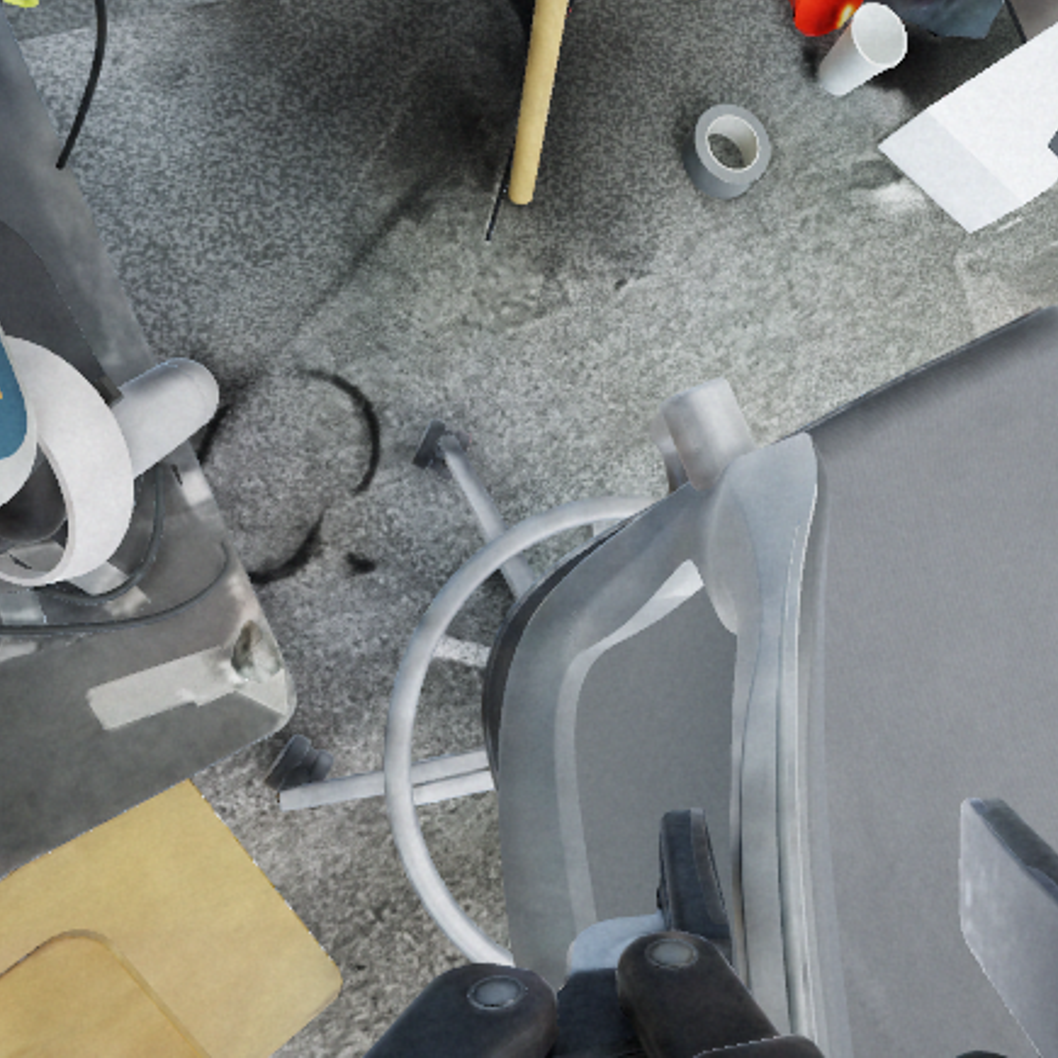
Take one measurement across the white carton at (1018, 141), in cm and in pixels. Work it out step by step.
Physical size ≈ 18.7 cm
Endpoints: (975, 77), (1048, 186)
Apparent size = √((1048 − 975)² + (186 − 77)²) = 131 px
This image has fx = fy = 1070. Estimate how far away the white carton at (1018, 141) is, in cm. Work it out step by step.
Depth = focal length × physical size / apparent size = 1070 × 18.7 / 131 = 152.7 cm
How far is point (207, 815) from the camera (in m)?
1.161
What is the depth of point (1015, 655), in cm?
65.7
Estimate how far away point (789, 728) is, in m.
0.155
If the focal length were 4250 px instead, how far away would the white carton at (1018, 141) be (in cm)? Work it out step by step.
Depth = focal length × physical size / apparent size = 4250 × 18.7 / 131 = 606.7 cm
